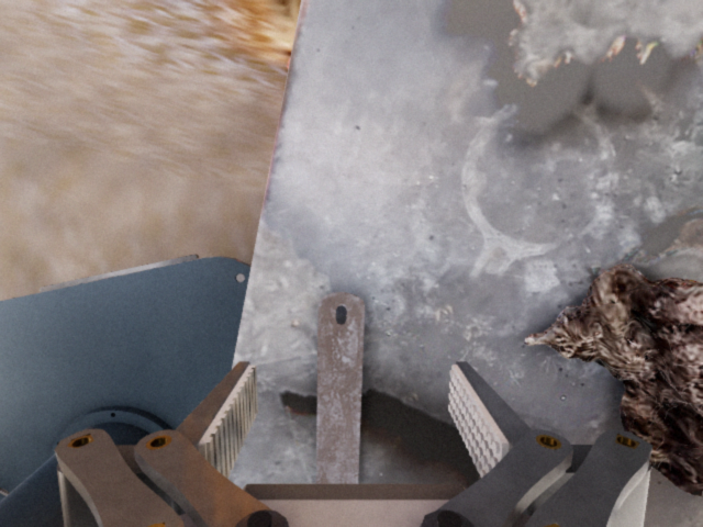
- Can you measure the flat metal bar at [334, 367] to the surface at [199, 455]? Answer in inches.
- 4.6 inches
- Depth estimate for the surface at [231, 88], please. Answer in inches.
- 26.8 inches
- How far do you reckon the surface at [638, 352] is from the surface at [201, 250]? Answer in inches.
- 27.6 inches
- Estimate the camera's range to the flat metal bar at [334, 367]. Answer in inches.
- 8.0 inches
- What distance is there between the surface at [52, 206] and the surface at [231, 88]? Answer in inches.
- 16.1 inches
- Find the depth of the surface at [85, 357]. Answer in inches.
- 19.7 inches
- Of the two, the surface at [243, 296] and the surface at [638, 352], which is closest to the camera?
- the surface at [638, 352]
